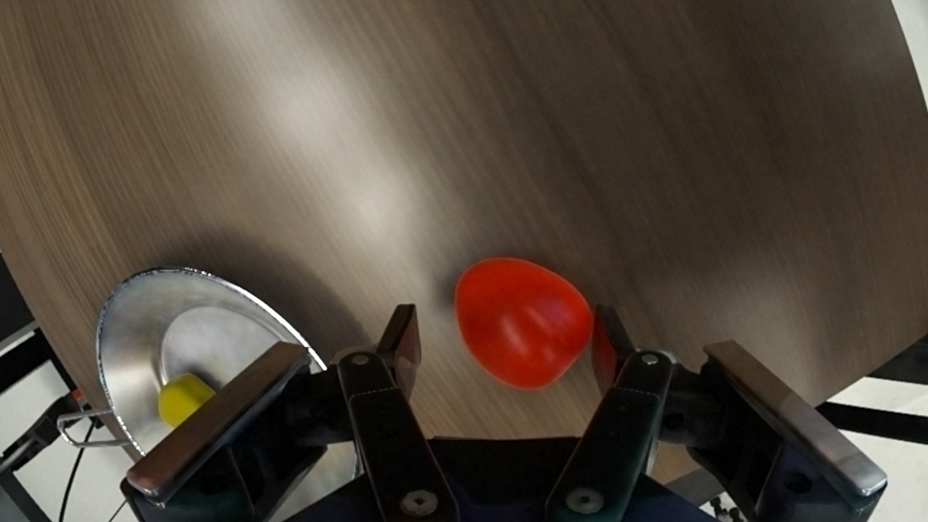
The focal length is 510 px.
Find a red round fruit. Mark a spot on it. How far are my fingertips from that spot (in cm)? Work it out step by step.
Where the fingertips would meet: pixel (506, 324), depth ~ 17.3 cm
Red round fruit: pixel (534, 309), depth ~ 15.1 cm
Ahead = object depth - fingertip depth = 15.1 - 17.3 = -2.2 cm
Right of the fingertips ~ 0.9 cm
Down from the fingertips ~ -0.8 cm
Distance = sqrt(ahead**2 + right**2 + down**2) = sqrt((-2.2)**2 + 0.9**2 + (-0.8)**2) = 2.5 cm
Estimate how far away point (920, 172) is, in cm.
16.7
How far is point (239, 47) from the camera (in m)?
0.16
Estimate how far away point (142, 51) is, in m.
0.16
